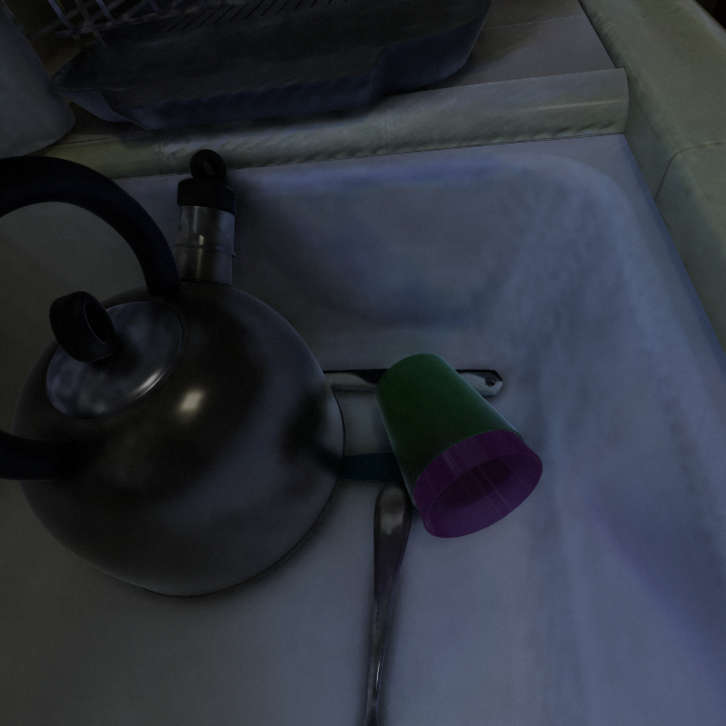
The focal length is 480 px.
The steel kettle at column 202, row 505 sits 9 inches from the camera.
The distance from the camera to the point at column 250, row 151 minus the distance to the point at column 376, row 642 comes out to 2 inches.
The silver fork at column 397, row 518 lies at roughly 12 inches from the camera.
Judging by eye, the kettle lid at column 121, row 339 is 10 inches from the camera.
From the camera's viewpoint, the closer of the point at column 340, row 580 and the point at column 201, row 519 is the point at column 201, row 519.
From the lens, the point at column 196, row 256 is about 12 inches away.
